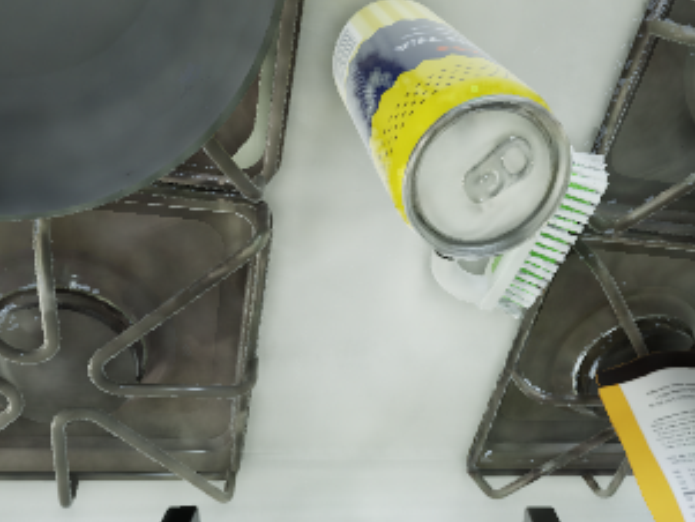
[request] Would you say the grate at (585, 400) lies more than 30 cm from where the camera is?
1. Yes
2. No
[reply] 1
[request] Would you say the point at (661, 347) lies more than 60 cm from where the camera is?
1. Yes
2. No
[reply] 2
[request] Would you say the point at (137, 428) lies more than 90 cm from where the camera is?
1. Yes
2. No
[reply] 2
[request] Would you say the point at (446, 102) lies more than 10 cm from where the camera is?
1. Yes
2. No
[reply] 1
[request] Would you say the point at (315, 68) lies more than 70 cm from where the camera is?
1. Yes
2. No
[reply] 2
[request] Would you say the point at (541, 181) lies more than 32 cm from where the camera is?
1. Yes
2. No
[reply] 2
